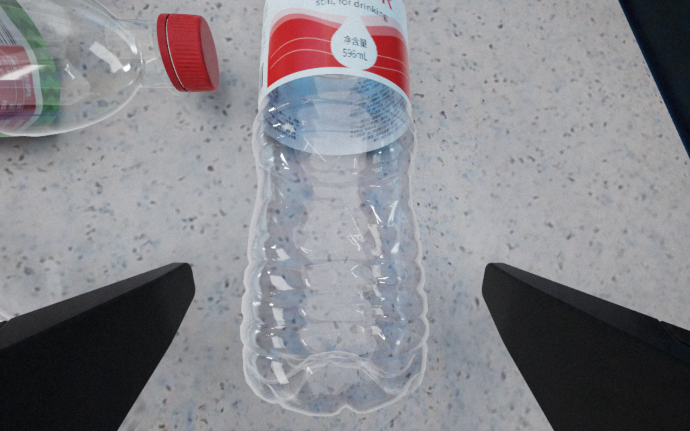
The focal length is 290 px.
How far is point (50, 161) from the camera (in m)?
0.14
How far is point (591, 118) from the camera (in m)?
0.19
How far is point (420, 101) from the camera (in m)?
0.17
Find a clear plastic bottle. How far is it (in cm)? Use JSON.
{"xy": [328, 283], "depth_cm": 7.9}
